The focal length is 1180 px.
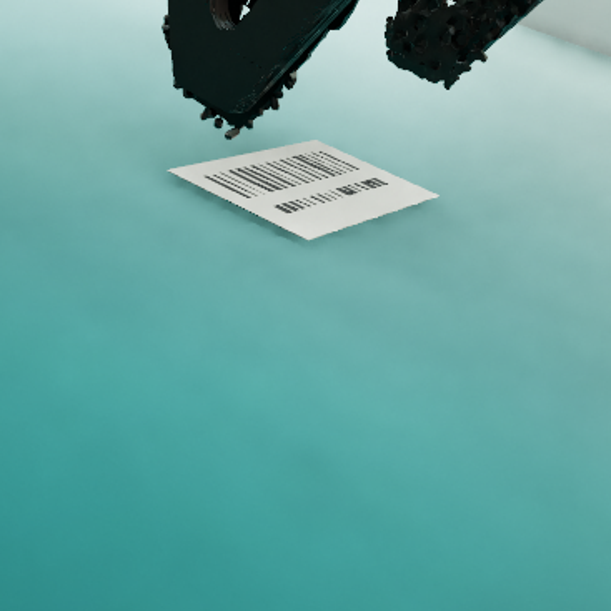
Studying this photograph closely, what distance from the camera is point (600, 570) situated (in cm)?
14.3

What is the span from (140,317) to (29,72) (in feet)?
0.373

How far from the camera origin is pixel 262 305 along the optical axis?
0.184 m

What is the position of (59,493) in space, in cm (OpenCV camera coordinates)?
(-2.6, 2.0, 12.7)

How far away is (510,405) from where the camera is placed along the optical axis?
177 mm

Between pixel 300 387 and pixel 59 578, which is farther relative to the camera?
pixel 300 387

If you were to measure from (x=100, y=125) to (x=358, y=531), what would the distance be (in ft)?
0.435

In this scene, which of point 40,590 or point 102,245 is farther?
point 102,245

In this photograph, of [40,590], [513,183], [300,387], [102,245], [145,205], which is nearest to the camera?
[40,590]

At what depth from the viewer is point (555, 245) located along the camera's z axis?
25.3cm

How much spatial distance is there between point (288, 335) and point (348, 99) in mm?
157

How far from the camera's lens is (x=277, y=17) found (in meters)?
0.183

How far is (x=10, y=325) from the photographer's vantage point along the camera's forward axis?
0.514 feet

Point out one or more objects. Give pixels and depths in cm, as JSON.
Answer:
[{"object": "white barcode label", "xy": [300, 200], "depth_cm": 23.0}]

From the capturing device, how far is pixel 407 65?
0.271m

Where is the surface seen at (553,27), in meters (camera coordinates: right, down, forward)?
(0.112, -0.125, 0.527)

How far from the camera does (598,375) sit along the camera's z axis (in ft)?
0.643
